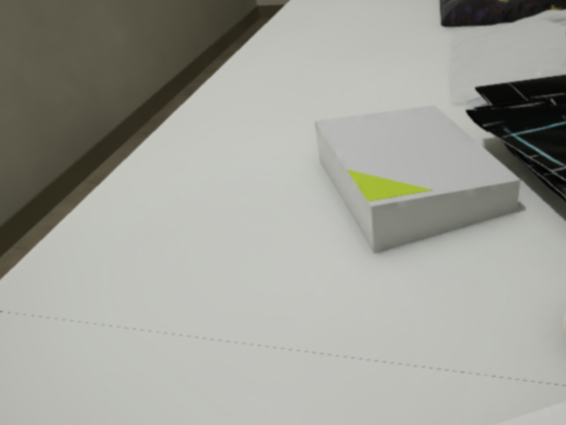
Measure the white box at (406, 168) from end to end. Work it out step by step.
True span: about 12.2 cm
Edge pixels: (336, 190), (482, 146)
Span in the image = sqrt((482 - 336)^2 + (190 - 146)^2) = 152 px
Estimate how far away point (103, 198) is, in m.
0.497
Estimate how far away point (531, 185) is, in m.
0.444
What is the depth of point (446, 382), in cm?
30.1
